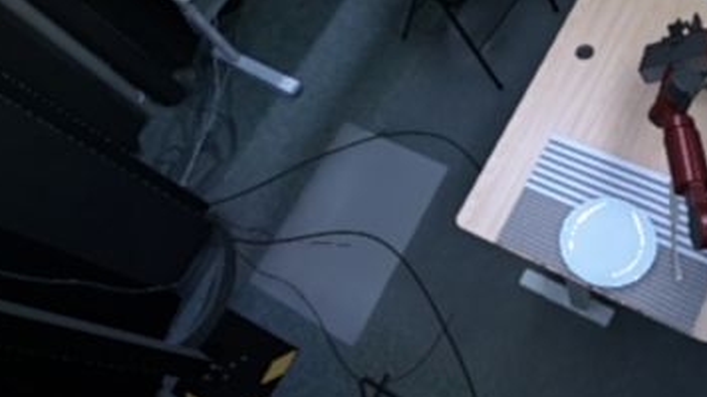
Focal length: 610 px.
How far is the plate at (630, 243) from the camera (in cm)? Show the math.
Real size ≈ 20.1 cm
Edges: (560, 242), (656, 242)
Size in pixels = 656 - 560 = 96 px
Distance from the camera = focal length * real size / size in pixels = 610 * 20.1 / 96 = 127.7 cm
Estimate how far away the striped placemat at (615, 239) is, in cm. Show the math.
Real size ≈ 29.9 cm
Edges: (592, 287), (649, 171)
Size in pixels = sqrt((649 - 592)^2 + (287 - 171)^2) = 129 px
Distance from the camera = focal length * real size / size in pixels = 610 * 29.9 / 129 = 141.4 cm
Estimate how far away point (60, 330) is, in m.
1.516
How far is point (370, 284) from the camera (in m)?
2.127
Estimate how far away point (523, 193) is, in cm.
143.6
